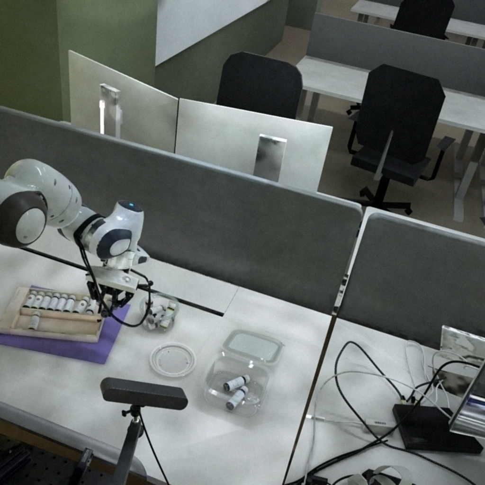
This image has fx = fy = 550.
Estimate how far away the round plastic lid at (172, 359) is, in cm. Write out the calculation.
Actual size ≈ 13.4 cm
Edges: (149, 359), (196, 359)
Size in pixels = 196 - 149 = 47 px
Distance = focal length · actual size / size in pixels = 550 · 13.4 / 47 = 156.8 cm
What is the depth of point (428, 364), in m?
1.716
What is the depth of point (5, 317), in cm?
159.3
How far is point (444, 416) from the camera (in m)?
1.519
